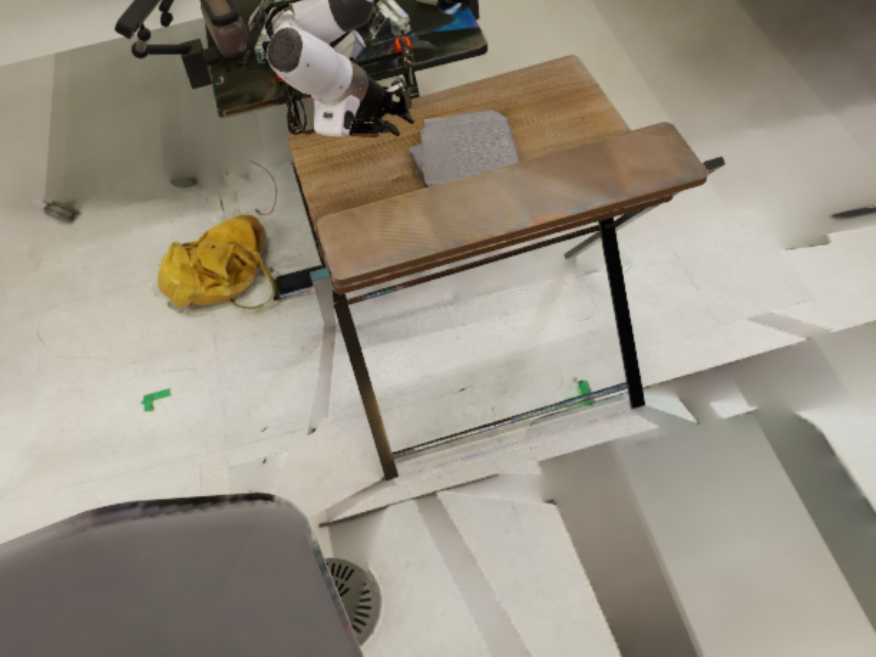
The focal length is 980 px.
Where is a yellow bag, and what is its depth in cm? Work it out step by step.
Position in the image: (212, 273)
Endpoints: (160, 263), (264, 263)
Size in the image = 264 − 160 = 104 px
Physical size ≈ 28.2 cm
Distance = focal length × physical size ÷ size in the image = 980 × 28.2 ÷ 104 = 265.7 cm
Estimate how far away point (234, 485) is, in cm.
228.3
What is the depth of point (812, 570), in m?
1.930
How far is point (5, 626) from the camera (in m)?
1.213
